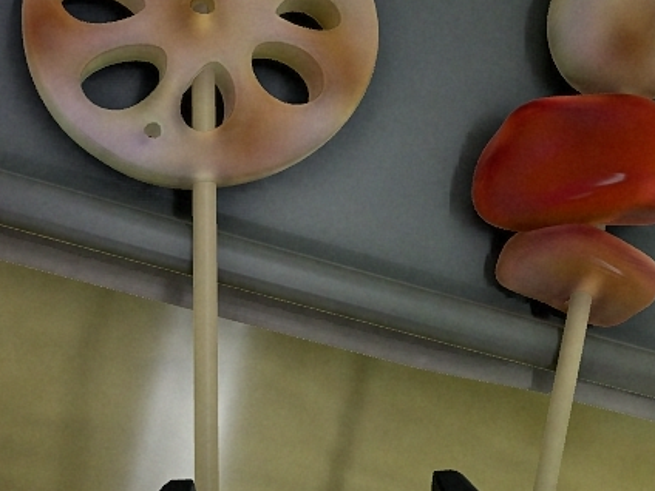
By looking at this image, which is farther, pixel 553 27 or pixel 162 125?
pixel 553 27

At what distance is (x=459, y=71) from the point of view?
0.607 feet

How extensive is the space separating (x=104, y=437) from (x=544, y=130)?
0.392 ft

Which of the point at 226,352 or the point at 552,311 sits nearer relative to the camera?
the point at 552,311

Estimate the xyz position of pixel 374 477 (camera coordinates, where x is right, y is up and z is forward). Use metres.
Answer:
(0.011, -0.056, 0.237)

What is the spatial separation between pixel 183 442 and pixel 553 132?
113 mm

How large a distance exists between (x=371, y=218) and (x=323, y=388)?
0.073 meters

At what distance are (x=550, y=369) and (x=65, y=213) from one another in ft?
0.281

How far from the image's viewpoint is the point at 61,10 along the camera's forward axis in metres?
0.149

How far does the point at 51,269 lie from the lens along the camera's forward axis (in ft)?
0.535

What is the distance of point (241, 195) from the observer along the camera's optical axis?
0.556 ft

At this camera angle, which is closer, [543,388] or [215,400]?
[215,400]

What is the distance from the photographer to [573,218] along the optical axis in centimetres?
16.6

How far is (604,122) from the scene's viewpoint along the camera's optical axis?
0.541 ft

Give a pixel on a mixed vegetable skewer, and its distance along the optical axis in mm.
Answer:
(564,165), 162 mm

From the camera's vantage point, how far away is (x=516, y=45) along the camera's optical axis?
0.622 ft

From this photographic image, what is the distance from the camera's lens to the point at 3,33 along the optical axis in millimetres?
162

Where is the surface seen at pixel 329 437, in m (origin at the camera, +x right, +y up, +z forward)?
(0.001, -0.046, 0.235)
